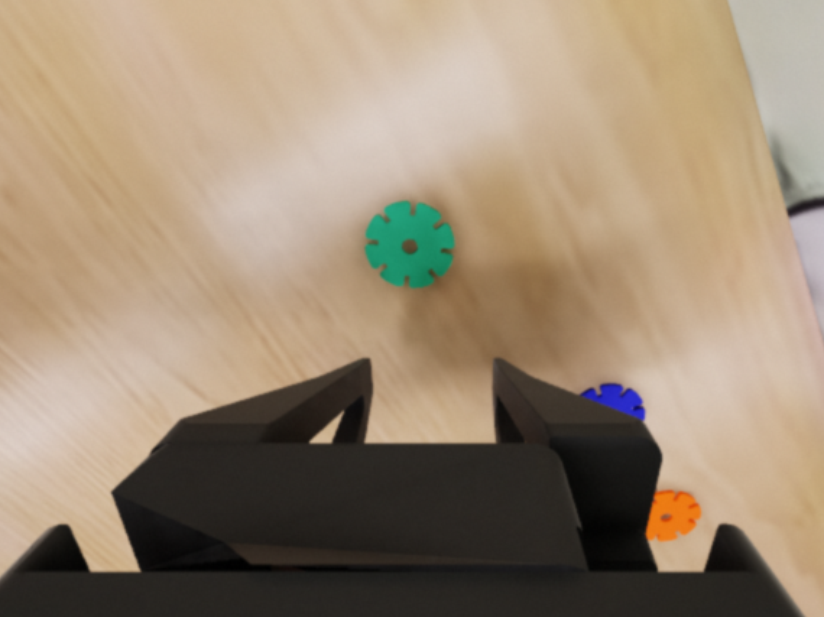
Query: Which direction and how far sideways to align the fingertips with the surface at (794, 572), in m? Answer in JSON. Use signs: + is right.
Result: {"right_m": 0.188}
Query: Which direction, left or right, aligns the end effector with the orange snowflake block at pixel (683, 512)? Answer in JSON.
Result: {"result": "right"}
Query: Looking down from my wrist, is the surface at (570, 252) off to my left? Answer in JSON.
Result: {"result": false}
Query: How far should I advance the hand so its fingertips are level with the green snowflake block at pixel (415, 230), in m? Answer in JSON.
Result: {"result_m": 0.022}
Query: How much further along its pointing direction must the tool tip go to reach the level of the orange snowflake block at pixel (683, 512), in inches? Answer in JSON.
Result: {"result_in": 0.9}
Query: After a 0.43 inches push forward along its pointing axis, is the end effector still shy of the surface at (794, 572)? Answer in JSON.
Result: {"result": true}
